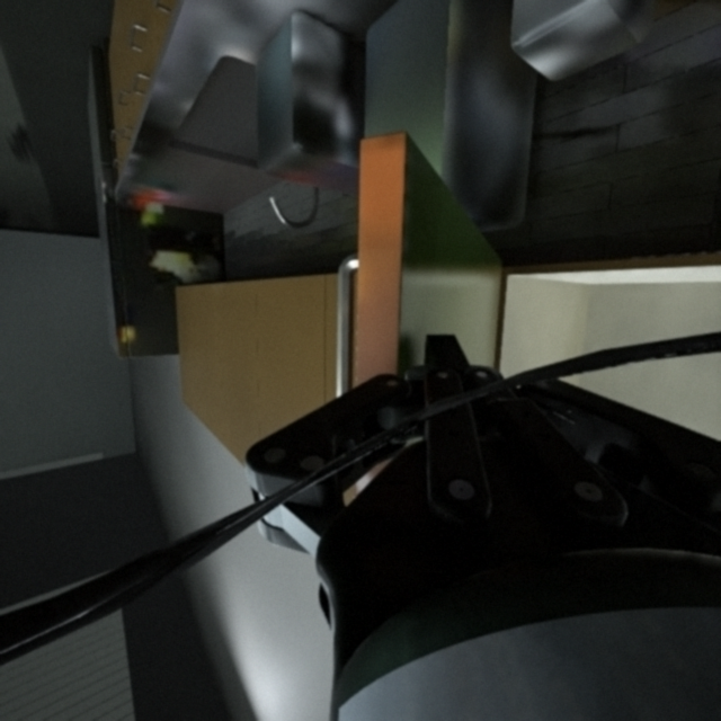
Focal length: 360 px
From the lens, the spot at pixel <564, 282> is about 66 centimetres away.
Looking at the spot at pixel <528, 139> and the spot at pixel <390, 705>, what sits nearer the lens is the spot at pixel <390, 705>.
Between the spot at pixel <492, 464> and the spot at pixel <530, 90>, the greater distance from the camera belongs to the spot at pixel <530, 90>.
In camera coordinates, the spot at pixel <404, 221> has a depth of 14 centimetres.
The depth at the spot at pixel <423, 273> is 17 centimetres.
Measured in 3D, the distance from the spot at pixel <530, 90> to the spot at pixel <390, 705> is 95 centimetres.
